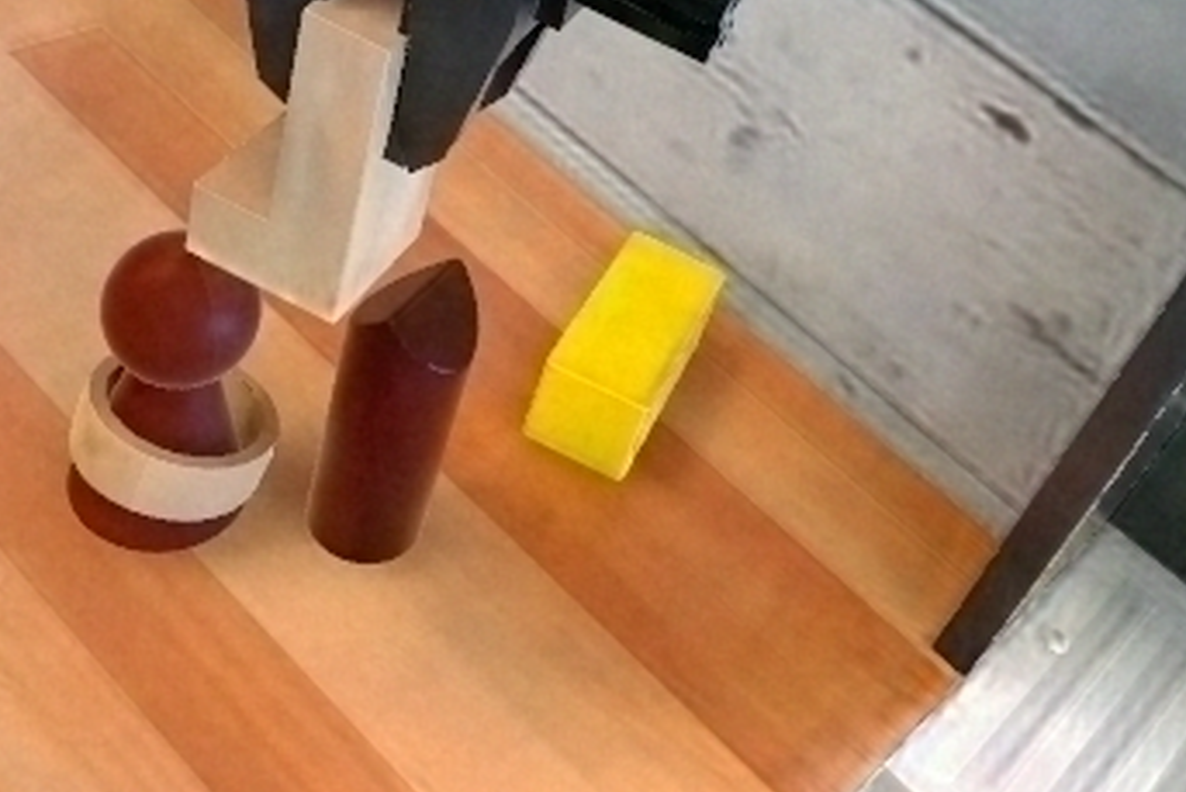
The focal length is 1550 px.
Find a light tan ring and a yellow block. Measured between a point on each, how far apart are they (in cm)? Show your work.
Light tan ring: at (198, 496), depth ~ 32.6 cm
Yellow block: at (613, 413), depth ~ 37.9 cm
Offset in the image plane ~ 8.3 cm
Depth offset = 37.9 - 32.6 = 5.3 cm
Total distance = sqrt(offset in the image plane**2 + depth offset**2) = sqrt(8.3**2 + 5.3**2) = 9.8 cm
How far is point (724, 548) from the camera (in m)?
0.39
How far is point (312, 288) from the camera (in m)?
0.26
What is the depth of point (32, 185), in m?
0.40
